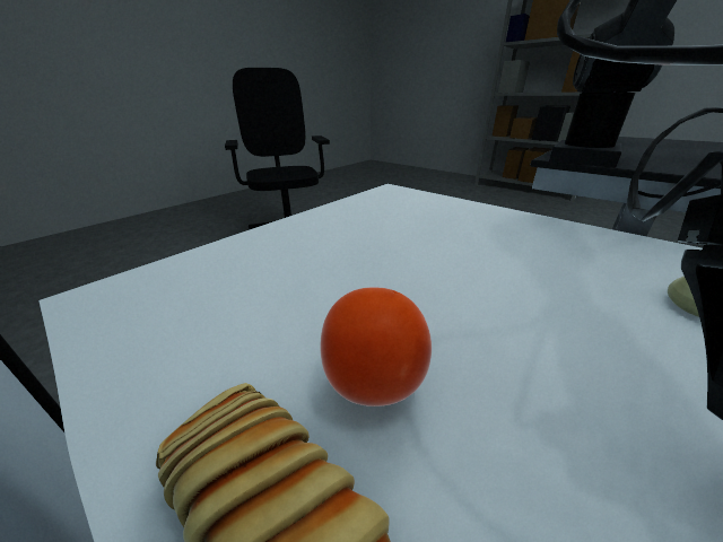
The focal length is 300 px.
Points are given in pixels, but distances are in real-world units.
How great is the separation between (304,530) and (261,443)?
40 mm

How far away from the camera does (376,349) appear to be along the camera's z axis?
0.550ft

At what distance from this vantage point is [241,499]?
120 mm

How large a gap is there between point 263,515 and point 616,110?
639mm

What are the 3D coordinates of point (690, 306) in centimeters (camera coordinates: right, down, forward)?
(30.8, 3.3, 28.2)

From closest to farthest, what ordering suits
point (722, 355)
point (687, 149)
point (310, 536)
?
point (310, 536)
point (722, 355)
point (687, 149)

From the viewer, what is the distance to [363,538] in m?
0.109

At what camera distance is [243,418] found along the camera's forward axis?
5.93 inches

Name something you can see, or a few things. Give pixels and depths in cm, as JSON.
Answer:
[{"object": "orange round fruit", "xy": [365, 368], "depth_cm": 16.9}]

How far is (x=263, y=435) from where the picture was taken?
141 mm

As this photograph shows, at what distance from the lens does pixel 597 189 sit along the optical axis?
19.40 inches

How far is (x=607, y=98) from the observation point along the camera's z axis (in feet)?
1.484

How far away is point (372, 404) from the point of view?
0.609 feet

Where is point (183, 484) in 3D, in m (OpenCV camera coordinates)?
(-0.076, 0.091, 0.129)

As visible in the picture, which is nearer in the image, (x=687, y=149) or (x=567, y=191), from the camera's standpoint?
(x=567, y=191)

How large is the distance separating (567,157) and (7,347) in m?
1.053

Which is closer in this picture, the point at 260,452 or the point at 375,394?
the point at 260,452

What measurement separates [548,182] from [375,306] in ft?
1.676
